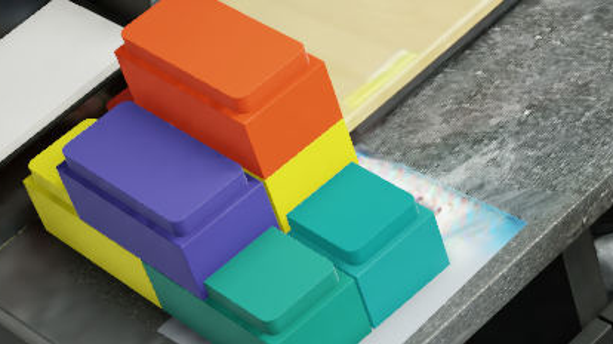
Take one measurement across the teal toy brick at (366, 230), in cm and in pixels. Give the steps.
Real span ≈ 12.5 cm
Endpoints: (323, 183), (420, 289)
Span in the image = √((420 − 323)² + (289 − 183)²) = 144 px
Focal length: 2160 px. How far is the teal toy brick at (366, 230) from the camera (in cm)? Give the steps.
Distance from the camera = focal length × real span ÷ span in the image = 2160 × 12.5 ÷ 144 = 187.5 cm
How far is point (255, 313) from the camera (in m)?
1.807
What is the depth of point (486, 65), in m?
2.100
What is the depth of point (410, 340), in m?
1.856
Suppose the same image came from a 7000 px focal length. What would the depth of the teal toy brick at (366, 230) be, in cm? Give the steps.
Distance from the camera = focal length × real span ÷ span in the image = 7000 × 12.5 ÷ 144 = 607.6 cm
